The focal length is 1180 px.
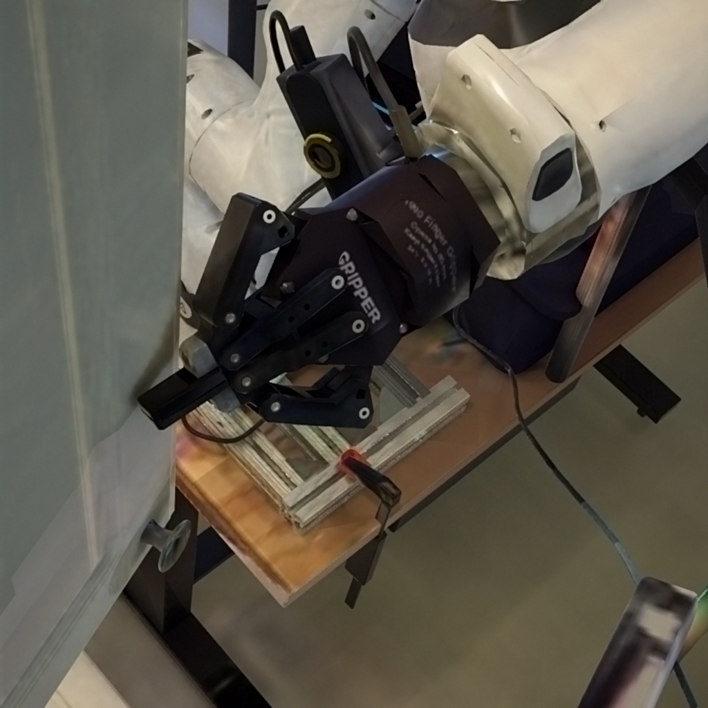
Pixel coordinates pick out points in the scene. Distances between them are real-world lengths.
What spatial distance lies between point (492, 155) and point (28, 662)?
0.320m

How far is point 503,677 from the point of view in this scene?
2.122m

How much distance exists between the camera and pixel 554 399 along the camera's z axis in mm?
2165

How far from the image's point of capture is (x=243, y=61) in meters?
1.509

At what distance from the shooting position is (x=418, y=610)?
7.116ft

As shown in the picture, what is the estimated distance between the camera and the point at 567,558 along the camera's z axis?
2272 mm

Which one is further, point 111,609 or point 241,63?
point 111,609

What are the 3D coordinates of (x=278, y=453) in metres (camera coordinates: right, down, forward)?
(-0.086, 0.114, 1.359)

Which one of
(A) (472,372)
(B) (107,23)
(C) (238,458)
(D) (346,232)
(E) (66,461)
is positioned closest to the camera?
(B) (107,23)

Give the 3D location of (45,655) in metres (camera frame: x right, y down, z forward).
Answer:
(-0.154, 0.151, 0.592)

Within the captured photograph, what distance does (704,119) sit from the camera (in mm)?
576

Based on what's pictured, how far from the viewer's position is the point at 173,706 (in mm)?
2009

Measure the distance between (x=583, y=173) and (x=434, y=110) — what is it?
7.5cm

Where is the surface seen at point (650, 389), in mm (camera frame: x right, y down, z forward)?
(598, 72, 2385)

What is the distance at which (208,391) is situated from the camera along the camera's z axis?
1.711 ft

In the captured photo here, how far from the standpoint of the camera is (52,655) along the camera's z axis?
59.7 centimetres

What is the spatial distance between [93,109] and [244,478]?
1038 millimetres

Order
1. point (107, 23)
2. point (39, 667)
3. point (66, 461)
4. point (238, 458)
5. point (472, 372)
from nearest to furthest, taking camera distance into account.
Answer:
point (107, 23) < point (66, 461) < point (39, 667) < point (238, 458) < point (472, 372)

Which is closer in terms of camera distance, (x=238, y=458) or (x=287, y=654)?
(x=238, y=458)

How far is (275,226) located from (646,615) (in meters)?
0.303

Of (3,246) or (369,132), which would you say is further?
(369,132)

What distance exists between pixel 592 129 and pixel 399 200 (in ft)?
0.317

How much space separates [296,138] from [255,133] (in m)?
0.038
